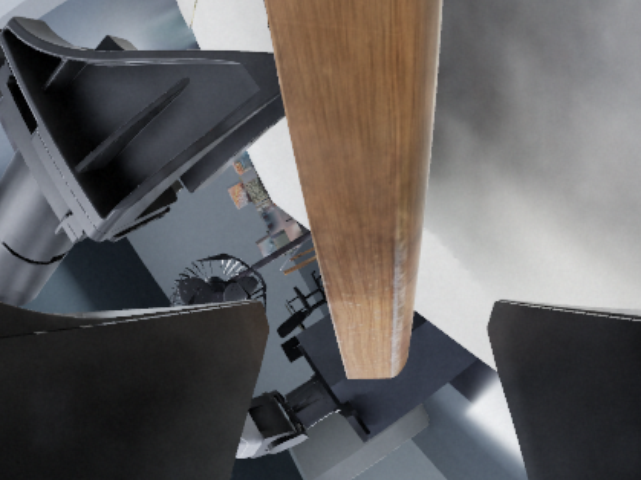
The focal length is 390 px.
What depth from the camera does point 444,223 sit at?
219 mm

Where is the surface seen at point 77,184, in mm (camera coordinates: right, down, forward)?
(-83, -20, 114)

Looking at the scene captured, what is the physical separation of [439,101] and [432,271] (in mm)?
141

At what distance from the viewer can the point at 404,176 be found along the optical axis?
0.077 meters

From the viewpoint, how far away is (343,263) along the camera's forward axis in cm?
10.1

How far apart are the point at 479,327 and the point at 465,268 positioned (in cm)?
5.3

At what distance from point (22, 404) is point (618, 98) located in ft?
0.448

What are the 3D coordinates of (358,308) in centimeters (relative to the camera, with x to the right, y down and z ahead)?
(1.2, 2.1, 11.8)

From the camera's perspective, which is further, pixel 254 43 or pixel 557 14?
pixel 254 43

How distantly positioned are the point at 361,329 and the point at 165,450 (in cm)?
8.7

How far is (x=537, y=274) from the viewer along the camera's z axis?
159 mm

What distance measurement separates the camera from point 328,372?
49.3 centimetres

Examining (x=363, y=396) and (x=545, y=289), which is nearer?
(x=545, y=289)

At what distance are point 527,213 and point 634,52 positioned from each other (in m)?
0.087

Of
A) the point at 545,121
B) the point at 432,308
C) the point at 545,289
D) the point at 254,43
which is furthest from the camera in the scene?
the point at 254,43

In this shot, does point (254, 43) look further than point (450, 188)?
Yes

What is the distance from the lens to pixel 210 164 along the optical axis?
0.577ft

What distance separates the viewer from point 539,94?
10.9 centimetres

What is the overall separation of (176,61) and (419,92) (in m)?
0.092

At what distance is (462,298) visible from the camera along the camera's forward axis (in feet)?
0.809

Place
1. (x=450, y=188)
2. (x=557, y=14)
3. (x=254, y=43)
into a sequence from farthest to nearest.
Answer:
(x=254, y=43), (x=450, y=188), (x=557, y=14)

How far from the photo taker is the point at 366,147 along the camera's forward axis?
0.072 meters

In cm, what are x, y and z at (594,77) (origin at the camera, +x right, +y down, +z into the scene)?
(7.7, -5.0, 8.6)
